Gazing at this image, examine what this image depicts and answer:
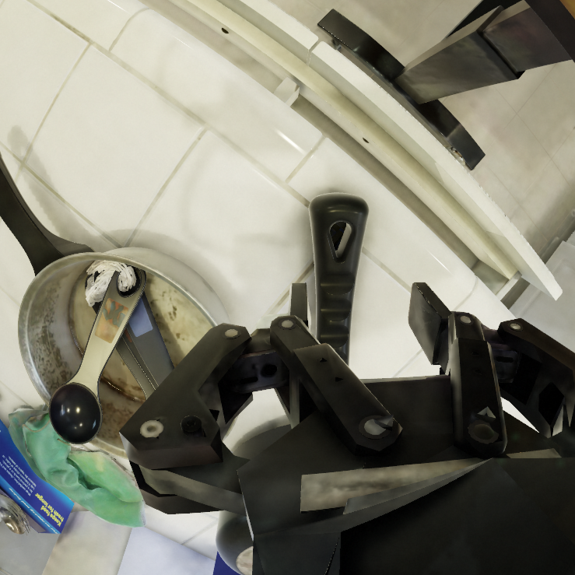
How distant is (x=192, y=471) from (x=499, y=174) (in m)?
1.319

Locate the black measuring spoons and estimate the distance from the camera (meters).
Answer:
[118, 326], 0.233 meters

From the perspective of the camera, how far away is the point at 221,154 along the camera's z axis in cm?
22.4

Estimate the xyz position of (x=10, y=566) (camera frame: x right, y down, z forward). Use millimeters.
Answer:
(-382, 385, 309)

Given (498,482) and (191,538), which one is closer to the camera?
(498,482)

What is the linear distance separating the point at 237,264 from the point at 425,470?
20.4cm

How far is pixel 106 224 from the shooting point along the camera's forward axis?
241mm

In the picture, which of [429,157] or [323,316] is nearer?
[323,316]

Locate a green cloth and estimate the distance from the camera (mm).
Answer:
(80, 471), 334 mm

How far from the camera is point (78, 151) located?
221 mm

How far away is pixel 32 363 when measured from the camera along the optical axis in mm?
223

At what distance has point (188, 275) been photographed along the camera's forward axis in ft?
0.761

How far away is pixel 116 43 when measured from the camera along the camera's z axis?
0.194 meters

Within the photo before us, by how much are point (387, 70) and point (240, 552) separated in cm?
103.9

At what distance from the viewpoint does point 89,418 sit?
0.242 meters

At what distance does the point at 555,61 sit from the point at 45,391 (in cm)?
63.7

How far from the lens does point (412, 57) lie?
3.129 ft

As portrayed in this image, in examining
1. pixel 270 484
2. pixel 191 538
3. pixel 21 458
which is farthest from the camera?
pixel 191 538

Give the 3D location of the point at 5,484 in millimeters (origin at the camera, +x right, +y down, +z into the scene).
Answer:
(-317, 224, 294)
